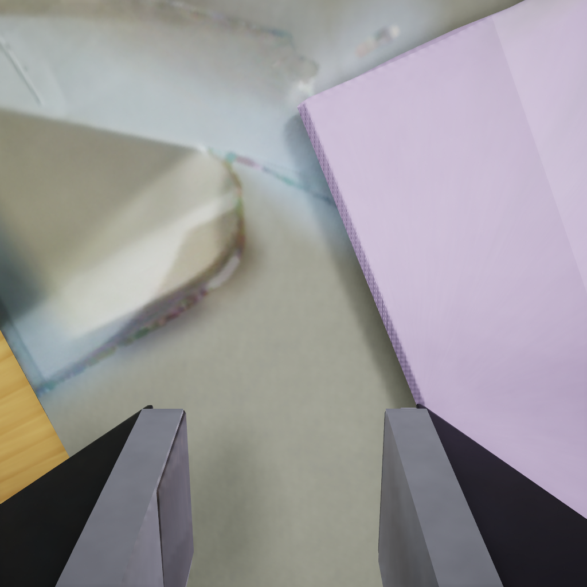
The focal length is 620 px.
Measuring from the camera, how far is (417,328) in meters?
0.143

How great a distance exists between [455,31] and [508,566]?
11.0 centimetres

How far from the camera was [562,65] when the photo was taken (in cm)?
11.4

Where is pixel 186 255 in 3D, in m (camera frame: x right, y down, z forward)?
(-0.030, -0.010, 0.172)

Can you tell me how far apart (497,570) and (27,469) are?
19.4cm

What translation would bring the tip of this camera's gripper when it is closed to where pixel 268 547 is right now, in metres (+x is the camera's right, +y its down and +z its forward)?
(-0.006, 0.048, 0.096)

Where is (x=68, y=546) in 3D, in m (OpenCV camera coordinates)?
(-0.023, 0.026, 0.064)

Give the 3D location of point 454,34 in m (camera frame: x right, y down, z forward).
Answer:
(0.031, -0.049, 0.118)

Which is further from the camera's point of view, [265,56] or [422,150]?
[265,56]

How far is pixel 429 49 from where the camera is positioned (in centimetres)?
12.1

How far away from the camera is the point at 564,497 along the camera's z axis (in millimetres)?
139

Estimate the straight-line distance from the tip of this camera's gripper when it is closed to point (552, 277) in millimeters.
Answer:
69

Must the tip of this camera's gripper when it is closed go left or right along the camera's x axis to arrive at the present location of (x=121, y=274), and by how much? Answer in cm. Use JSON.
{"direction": "left", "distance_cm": 4.8}

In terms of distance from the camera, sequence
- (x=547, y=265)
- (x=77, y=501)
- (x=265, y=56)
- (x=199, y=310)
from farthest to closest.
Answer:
(x=199, y=310)
(x=265, y=56)
(x=547, y=265)
(x=77, y=501)

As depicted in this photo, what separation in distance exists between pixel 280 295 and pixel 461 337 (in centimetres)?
5.0

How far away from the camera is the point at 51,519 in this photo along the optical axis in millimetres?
68

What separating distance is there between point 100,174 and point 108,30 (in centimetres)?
3.7

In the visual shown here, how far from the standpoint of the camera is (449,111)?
12.3 cm

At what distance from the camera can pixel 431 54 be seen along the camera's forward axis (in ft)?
0.398

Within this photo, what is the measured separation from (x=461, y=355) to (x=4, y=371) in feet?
0.490

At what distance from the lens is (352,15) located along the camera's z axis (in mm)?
142

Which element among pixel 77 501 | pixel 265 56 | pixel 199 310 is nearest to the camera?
pixel 77 501

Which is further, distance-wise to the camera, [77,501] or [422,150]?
[422,150]

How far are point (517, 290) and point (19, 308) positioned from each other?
0.481ft

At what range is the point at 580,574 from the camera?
0.060m

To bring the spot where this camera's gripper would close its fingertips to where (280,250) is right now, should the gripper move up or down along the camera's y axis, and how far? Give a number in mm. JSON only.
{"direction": "up", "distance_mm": 41}

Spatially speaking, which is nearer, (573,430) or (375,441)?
(573,430)
